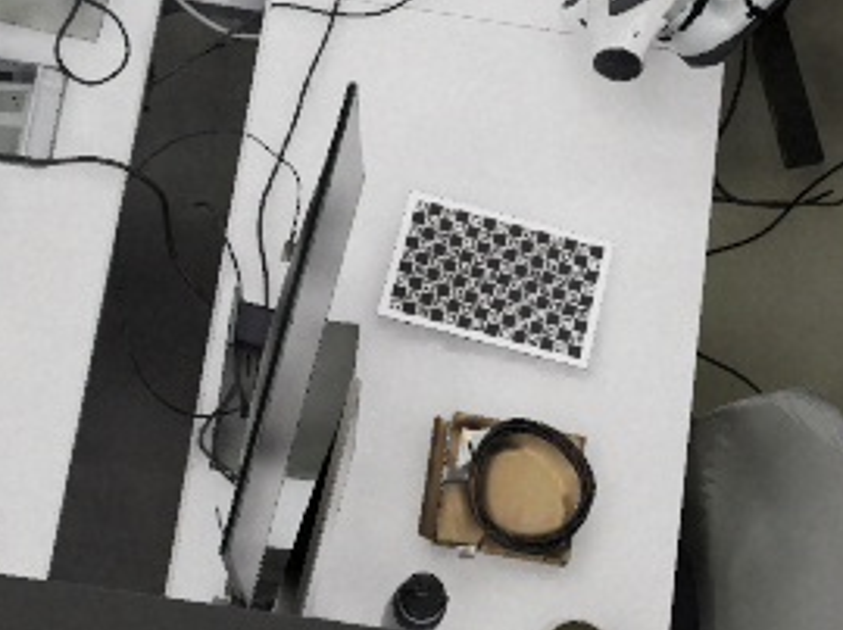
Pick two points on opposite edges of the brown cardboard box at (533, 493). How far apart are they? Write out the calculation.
Real size ≈ 14.2 cm
Endpoints: (488, 449), (563, 523)
Size in pixels = √((563 − 488)² + (523 − 449)²) = 105 px
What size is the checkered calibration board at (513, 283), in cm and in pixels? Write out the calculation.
Real size ≈ 30.0 cm
Endpoints: (393, 252), (598, 305)
Size in pixels = √((598 − 393)² + (305 − 252)²) = 212 px
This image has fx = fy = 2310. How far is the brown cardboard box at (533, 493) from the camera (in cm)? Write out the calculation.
Depth = focal length × real size ÷ size in pixels = 2310 × 14.2 ÷ 105 = 312.4 cm
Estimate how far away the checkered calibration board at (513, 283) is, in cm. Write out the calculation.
Depth = focal length × real size ÷ size in pixels = 2310 × 30.0 ÷ 212 = 326.9 cm
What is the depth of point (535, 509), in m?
3.13
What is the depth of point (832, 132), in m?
4.22
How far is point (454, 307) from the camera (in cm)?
324.4
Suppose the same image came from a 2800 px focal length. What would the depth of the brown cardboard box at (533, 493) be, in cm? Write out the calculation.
Depth = focal length × real size ÷ size in pixels = 2800 × 14.2 ÷ 105 = 378.7 cm
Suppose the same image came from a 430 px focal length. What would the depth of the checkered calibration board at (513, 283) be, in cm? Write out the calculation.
Depth = focal length × real size ÷ size in pixels = 430 × 30.0 ÷ 212 = 60.8 cm
